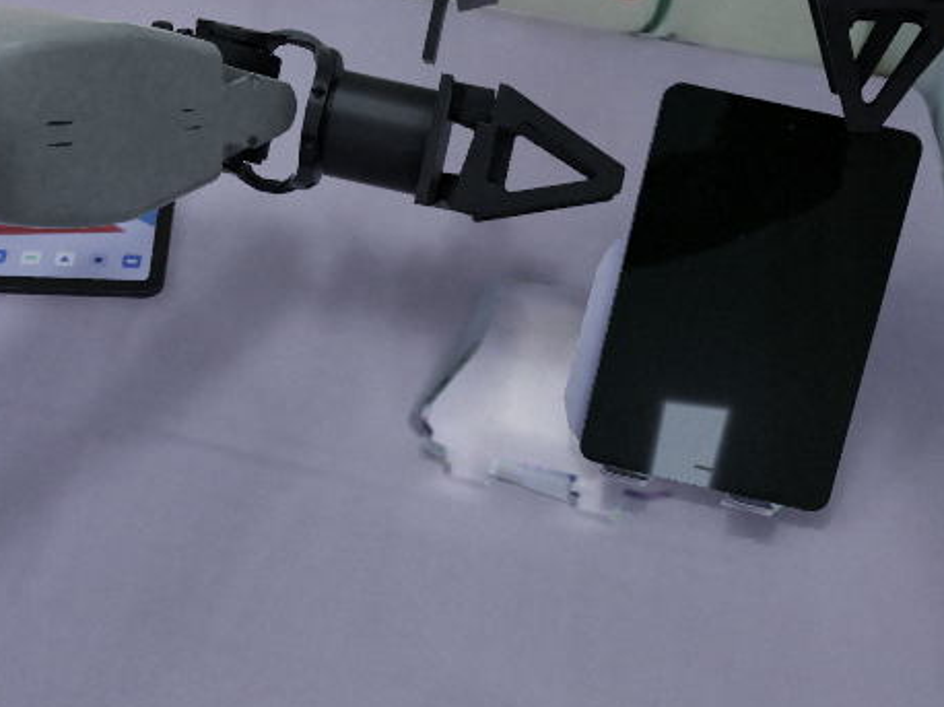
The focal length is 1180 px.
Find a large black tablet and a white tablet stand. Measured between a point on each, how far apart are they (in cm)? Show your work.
Large black tablet: pixel (755, 343), depth ≈ 62.6 cm
White tablet stand: pixel (582, 382), depth ≈ 64.0 cm
Gap in the image plane ≈ 9.2 cm
Depth gap = 64.0 − 62.6 = 1.4 cm
Straight-line distance = √(gap in the image plane² + depth gap²) = √(9.2² + 1.4²) = 9.3 cm
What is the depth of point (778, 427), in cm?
63.0
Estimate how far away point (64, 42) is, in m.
0.495
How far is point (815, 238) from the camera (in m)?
0.618
